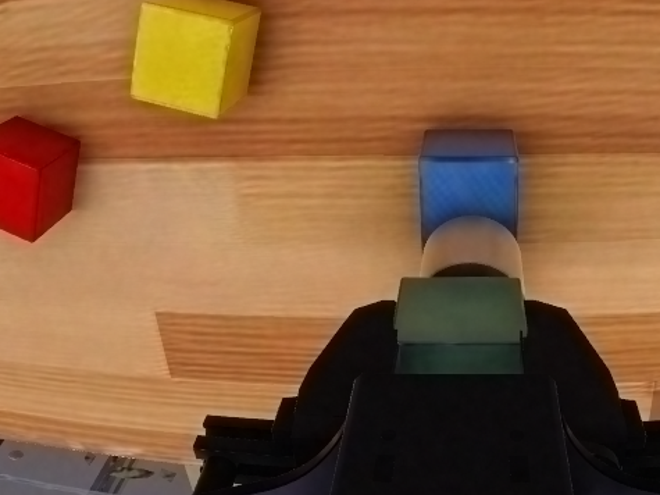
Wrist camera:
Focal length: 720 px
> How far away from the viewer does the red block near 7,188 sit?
Approximately 229 millimetres.
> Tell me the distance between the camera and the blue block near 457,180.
Approximately 200 millimetres.
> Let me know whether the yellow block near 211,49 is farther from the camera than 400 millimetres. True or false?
False.
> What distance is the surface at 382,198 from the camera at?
Approximately 238 millimetres.
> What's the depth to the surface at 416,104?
Approximately 222 millimetres.
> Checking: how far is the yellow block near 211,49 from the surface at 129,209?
Approximately 85 millimetres.
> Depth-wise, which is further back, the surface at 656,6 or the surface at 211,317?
The surface at 211,317.
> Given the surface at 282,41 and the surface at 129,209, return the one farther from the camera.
The surface at 129,209.
